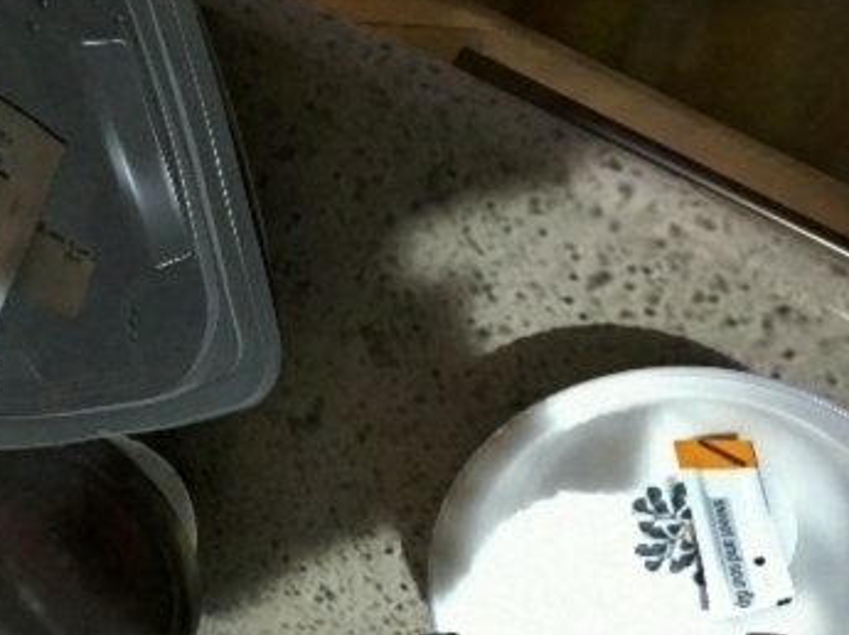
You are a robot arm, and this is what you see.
**Question:** How about the sauce packet at (732, 527), does it exceed 0.06 m across? Yes or no?
**Answer:** No

